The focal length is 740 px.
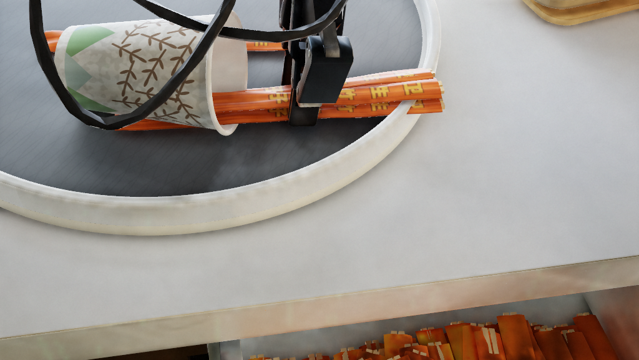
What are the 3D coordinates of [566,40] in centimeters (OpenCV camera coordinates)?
(22.9, -12.8, 68.4)

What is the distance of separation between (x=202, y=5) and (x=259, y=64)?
100mm

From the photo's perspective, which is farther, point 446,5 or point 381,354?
point 446,5

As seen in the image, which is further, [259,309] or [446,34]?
[446,34]

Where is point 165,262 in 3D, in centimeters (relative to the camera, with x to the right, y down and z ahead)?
(-10.3, 5.5, 49.5)

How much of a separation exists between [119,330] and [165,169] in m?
0.119

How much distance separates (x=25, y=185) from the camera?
493 mm

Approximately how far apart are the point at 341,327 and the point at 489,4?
0.341m

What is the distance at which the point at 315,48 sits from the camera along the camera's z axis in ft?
1.505

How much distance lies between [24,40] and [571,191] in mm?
459

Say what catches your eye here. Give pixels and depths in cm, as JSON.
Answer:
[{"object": "orange stick packet", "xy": [487, 352], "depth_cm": 60.4}]

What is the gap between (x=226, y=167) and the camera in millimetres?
529

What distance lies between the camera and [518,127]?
60.0 cm

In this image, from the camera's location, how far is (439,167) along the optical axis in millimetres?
566

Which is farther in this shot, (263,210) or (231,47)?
(231,47)

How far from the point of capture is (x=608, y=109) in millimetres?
619

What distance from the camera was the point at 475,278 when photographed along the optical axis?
49.7 centimetres

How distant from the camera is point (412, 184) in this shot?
1.812 ft
